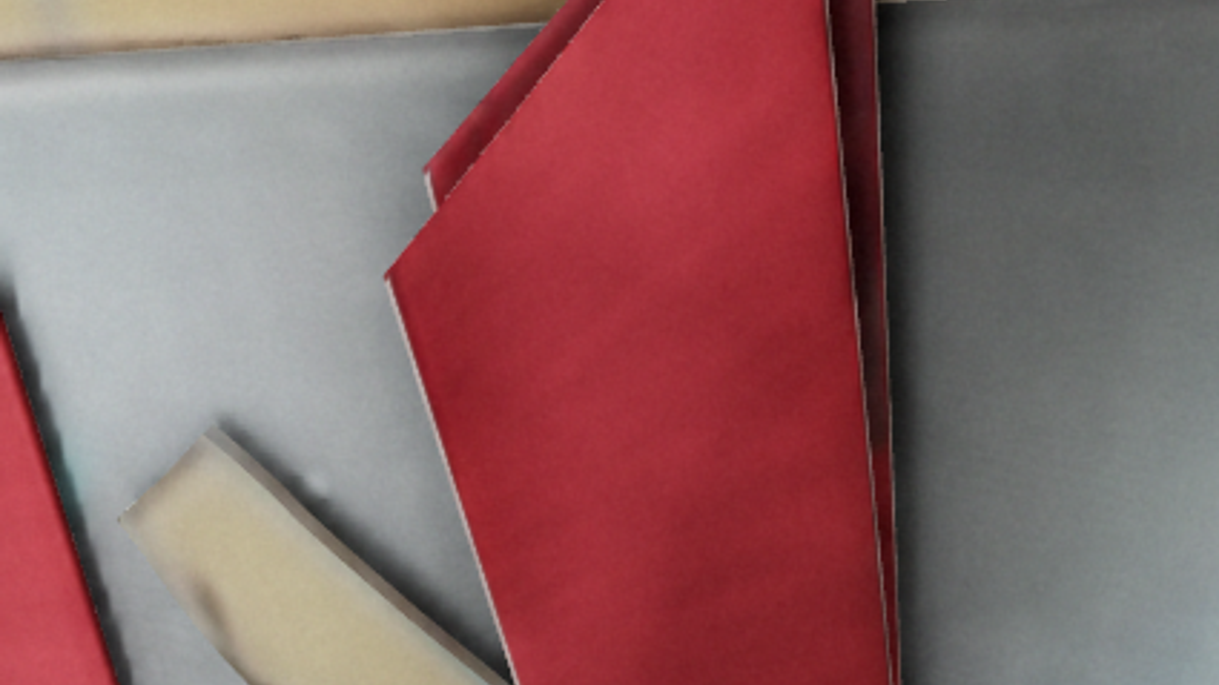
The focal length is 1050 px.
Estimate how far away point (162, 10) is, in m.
0.087
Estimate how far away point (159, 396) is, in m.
0.102
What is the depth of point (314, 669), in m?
0.114
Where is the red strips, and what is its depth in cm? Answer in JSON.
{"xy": [684, 310], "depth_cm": 7.6}
